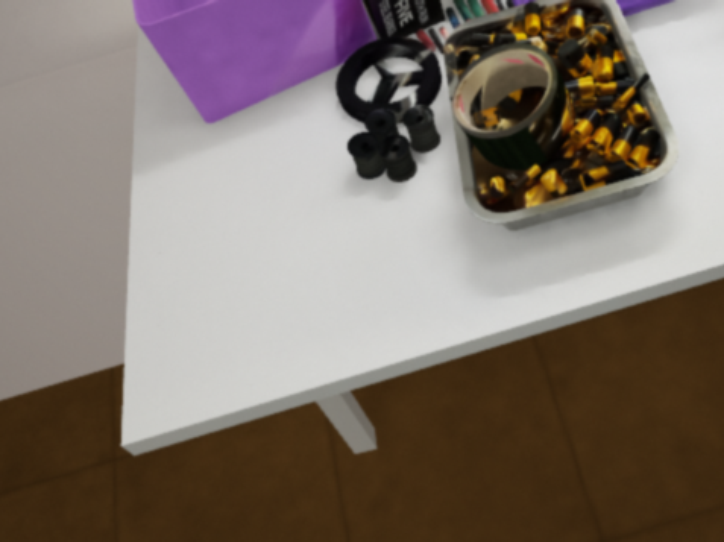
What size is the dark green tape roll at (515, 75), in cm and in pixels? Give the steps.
True size ~ 10.6 cm
Edges: (484, 53), (543, 162)
Size in the image = sqrt((543 - 484)**2 + (162 - 53)**2) = 124 px
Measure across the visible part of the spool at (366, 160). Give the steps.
True size ~ 4.4 cm
Edges: (359, 133), (371, 178)
Size in the image = sqrt((371 - 359)**2 + (178 - 133)**2) = 47 px
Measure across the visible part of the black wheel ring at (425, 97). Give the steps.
True size ~ 10.8 cm
Edges: (341, 104), (436, 57)
Size in the image = sqrt((436 - 341)**2 + (104 - 57)**2) = 106 px
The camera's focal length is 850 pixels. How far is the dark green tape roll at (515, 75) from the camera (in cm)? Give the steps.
Distance = focal length * true size / size in the image = 850 * 10.6 / 124 = 72.7 cm
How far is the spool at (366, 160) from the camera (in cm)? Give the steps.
Distance = focal length * true size / size in the image = 850 * 4.4 / 47 = 79.6 cm
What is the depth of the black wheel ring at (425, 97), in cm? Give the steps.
Distance = focal length * true size / size in the image = 850 * 10.8 / 106 = 86.6 cm
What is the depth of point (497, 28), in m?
0.832
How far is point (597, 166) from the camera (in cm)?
72.0
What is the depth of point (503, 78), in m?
0.752
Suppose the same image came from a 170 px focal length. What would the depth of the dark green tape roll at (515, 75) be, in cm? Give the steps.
Distance = focal length * true size / size in the image = 170 * 10.6 / 124 = 14.5 cm
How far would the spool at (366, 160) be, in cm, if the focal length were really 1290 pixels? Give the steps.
Distance = focal length * true size / size in the image = 1290 * 4.4 / 47 = 120.8 cm
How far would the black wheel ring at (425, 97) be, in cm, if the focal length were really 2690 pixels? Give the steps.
Distance = focal length * true size / size in the image = 2690 * 10.8 / 106 = 274.1 cm
